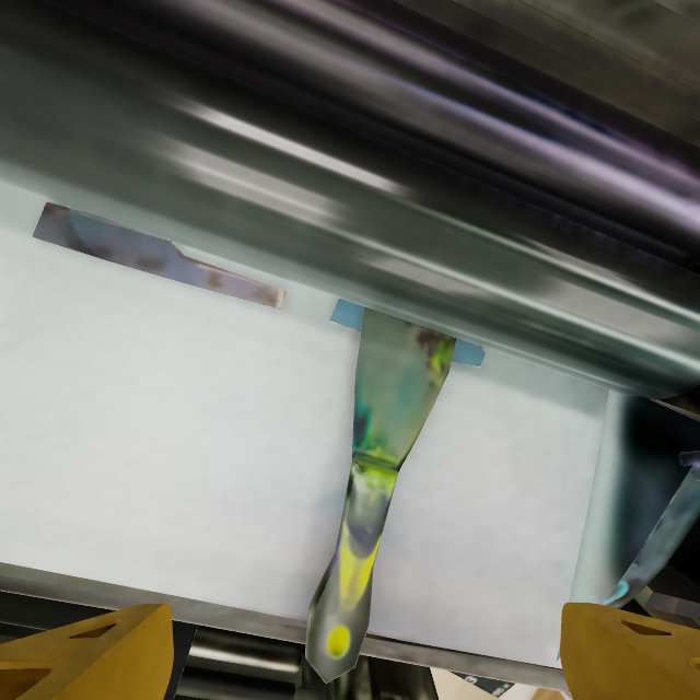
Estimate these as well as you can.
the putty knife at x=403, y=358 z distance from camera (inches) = 9
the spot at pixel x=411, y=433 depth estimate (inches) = 9
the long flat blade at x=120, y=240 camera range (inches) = 8
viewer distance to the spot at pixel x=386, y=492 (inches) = 8
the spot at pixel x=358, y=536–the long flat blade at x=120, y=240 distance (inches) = 8
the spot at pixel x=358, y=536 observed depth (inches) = 8
